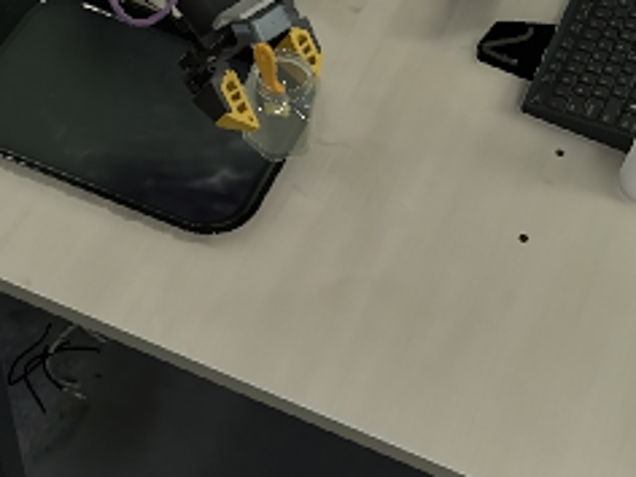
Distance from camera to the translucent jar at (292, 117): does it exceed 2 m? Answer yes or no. No
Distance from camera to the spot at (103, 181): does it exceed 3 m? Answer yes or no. No
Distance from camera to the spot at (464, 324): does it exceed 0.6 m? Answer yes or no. Yes
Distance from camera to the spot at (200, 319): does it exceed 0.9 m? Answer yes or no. Yes
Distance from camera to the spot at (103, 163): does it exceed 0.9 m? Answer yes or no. Yes
